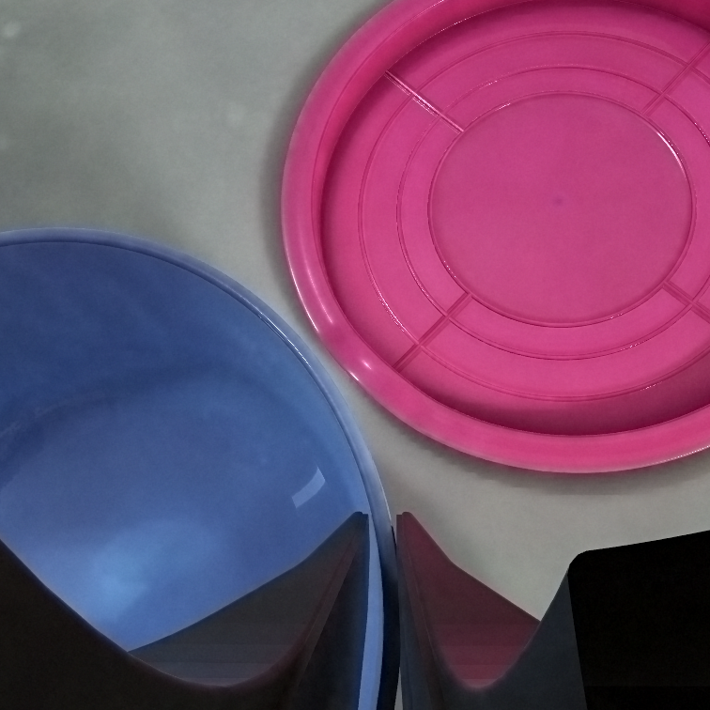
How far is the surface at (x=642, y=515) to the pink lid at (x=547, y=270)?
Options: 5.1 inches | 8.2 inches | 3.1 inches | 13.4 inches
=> 3.1 inches
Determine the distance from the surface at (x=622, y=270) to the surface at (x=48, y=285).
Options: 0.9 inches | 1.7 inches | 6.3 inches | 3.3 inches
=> 6.3 inches
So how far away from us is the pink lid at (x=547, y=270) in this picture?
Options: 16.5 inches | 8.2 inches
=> 8.2 inches
